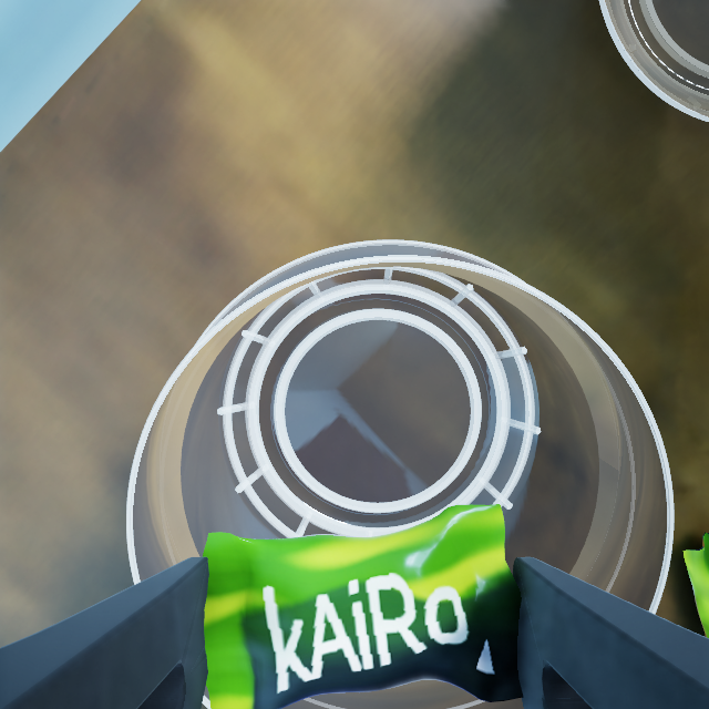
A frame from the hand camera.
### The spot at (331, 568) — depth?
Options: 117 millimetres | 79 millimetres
79 millimetres

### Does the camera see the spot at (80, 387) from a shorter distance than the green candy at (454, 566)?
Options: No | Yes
No

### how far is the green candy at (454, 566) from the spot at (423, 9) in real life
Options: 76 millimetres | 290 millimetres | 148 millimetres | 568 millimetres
148 millimetres

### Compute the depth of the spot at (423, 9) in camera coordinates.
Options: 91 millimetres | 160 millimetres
160 millimetres

